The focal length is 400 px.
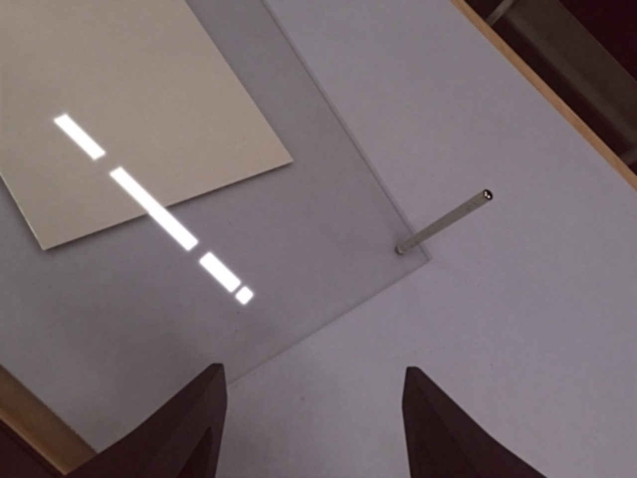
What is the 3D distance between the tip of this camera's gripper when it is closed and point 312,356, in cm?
8.7

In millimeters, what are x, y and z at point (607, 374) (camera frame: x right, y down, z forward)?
(207, 97, 289)

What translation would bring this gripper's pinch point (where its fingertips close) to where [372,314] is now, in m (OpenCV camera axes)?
(0.030, 0.003, 0.111)

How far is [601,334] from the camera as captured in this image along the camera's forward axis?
0.31 m

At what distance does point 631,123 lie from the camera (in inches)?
58.85

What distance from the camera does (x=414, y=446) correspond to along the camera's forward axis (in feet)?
0.30

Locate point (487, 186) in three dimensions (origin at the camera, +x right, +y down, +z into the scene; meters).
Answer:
(0.135, -0.042, 0.322)

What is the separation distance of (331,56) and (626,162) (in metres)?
1.71

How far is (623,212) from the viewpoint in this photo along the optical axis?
1.371 ft

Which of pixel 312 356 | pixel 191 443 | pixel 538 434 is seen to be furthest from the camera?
pixel 538 434

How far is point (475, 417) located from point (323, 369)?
0.09m

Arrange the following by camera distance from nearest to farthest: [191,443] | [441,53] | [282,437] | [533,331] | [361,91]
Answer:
[191,443]
[282,437]
[533,331]
[361,91]
[441,53]

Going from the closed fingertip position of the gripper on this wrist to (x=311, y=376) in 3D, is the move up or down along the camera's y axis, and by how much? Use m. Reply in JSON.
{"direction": "down", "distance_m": 0.026}

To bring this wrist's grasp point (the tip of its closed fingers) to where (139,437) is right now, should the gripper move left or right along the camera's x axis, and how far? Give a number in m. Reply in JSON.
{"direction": "left", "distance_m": 0.029}

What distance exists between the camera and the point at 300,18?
303 mm

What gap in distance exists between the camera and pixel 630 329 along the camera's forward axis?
32.8 cm

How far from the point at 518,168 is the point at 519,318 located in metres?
0.15

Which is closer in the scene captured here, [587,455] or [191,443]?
[191,443]

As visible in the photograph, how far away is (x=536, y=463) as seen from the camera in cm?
22.4

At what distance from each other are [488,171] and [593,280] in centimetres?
12.6

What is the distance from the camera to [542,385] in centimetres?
25.3

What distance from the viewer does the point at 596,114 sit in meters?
1.54

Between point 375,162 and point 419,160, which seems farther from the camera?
point 419,160

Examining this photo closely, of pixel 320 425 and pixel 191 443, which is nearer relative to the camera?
pixel 191 443

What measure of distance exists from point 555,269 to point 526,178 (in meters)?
0.09

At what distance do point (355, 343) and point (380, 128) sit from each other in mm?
160

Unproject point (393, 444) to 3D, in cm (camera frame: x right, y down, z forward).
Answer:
(3.6, 9.7, 19.0)
